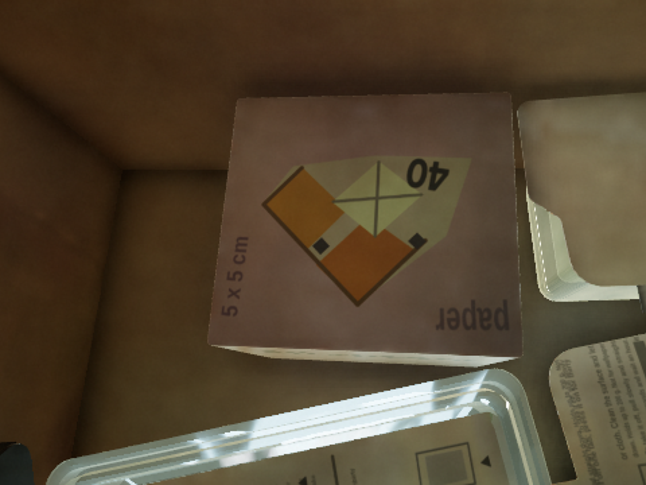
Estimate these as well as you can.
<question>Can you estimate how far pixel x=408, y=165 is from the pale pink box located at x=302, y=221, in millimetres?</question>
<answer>about 25 mm</answer>
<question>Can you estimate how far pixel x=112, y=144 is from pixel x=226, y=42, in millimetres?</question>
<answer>about 70 mm</answer>
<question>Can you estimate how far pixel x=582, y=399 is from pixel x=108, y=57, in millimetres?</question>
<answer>about 136 mm</answer>
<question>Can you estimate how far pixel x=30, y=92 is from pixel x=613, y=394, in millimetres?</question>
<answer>about 164 mm</answer>
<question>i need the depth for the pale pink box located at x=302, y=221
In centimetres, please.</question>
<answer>about 10.3 cm</answer>
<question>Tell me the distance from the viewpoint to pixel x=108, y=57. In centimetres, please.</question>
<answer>about 11.5 cm</answer>
